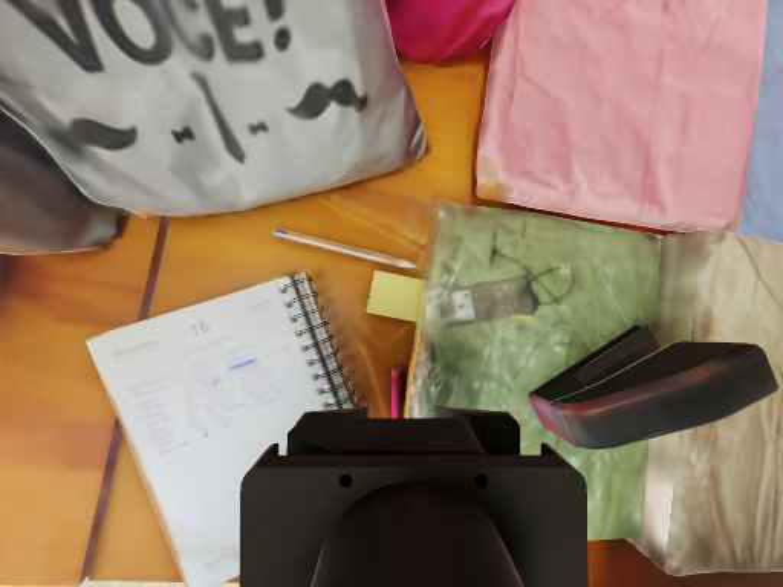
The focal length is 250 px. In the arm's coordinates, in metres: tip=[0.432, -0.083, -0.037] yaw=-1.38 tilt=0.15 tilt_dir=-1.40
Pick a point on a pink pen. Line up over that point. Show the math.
Pink pen: at (396, 376)
Spot straight below the gripper: (390, 388)
Error right in the picture ≈ 0.005 m
Error up in the picture ≈ 0.013 m
Picture right, in the arm's axes = (cos(yaw), sin(yaw)) = (cos(-1.38), sin(-1.38)) = (0.190, -0.982)
Picture up, in the arm's axes = (-sin(yaw), cos(yaw)) = (0.982, 0.190)
Move = error right × picture right + error up × picture up = 0.005 × (0.190, -0.982) + 0.013 × (0.982, 0.190) = (0.014, -0.002) m
Goal = tip + move = (0.432, -0.083) + (0.014, -0.002) = (0.446, -0.085) m
Distance to move = √(0.014² + (-0.002)²) = 0.014 m
Already lined up (within 0.02 m)? 0.014 < 0.02, so yes
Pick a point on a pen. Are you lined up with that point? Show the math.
Pen: at (347, 249)
Spot straight below the gripper: (390, 388)
Error right in the picture ≈ -0.037 m
Error up in the picture ≈ 0.123 m
Picture right, in the arm's axes = (cos(yaw), sin(yaw)) = (cos(-1.38), sin(-1.38)) = (0.190, -0.982)
Picture up, in the arm's axes = (-sin(yaw), cos(yaw)) = (0.982, 0.190)
Move = error right × picture right + error up × picture up = -0.037 × (0.190, -0.982) + 0.123 × (0.982, 0.190) = (0.114, 0.060) m
Goal = tip + move = (0.432, -0.083) + (0.114, 0.060) = (0.546, -0.023) m
Distance to move = √(0.114² + 0.060²) = 0.129 m
Lined up (within 0.02 m)? 0.129 ≥ 0.02, so no
